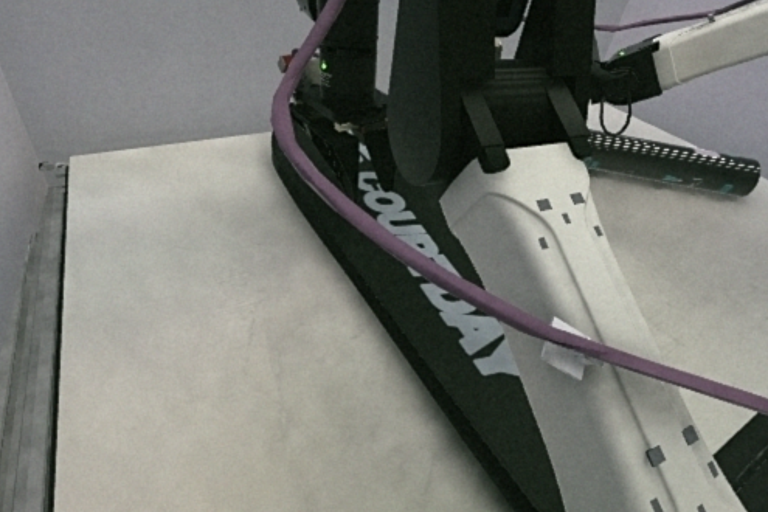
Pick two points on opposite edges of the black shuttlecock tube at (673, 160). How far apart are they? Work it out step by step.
True span ≈ 6.6 cm
Opposite edges: (669, 183), (676, 144)
Span in pixels = sqrt((676 - 669)^2 + (183 - 144)^2) = 40 px
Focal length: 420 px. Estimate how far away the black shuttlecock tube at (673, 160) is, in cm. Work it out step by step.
Depth = focal length * true span / span in pixels = 420 * 6.6 / 40 = 69.3 cm
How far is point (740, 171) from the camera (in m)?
0.70
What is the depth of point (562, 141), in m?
0.21
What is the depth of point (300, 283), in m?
0.46
